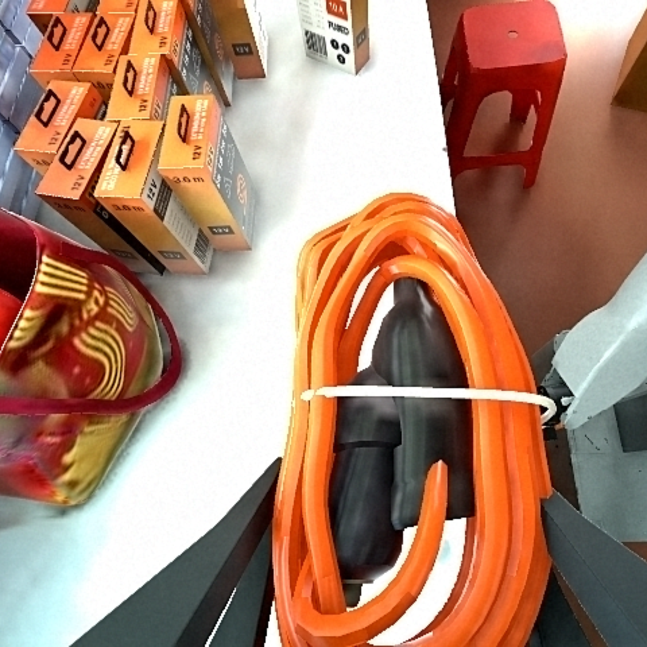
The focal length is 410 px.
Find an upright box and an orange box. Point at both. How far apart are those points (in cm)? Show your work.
Upright box: pixel (134, 201), depth ~ 42.7 cm
Orange box: pixel (41, 132), depth ~ 45.2 cm
Difference in the image plane ~ 14.5 cm
Depth difference = 45.2 - 42.7 = 2.5 cm
Straight-line distance = sqrt(difference in the image plane**2 + depth difference**2) = sqrt(14.5**2 + 2.5**2) = 14.7 cm
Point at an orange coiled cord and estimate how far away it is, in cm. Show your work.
Location: (384, 468)
Opposite edges: (289, 417), (541, 426)
Span in pixels = sqrt((541 - 289)**2 + (426 - 417)**2) = 252 px
Physical span ~ 6.4 cm
Distance = focal length * physical span / span in pixels = 410 * 6.4 / 252 = 10.4 cm
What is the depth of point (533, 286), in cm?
140.1
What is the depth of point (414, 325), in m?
0.11
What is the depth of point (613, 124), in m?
1.66
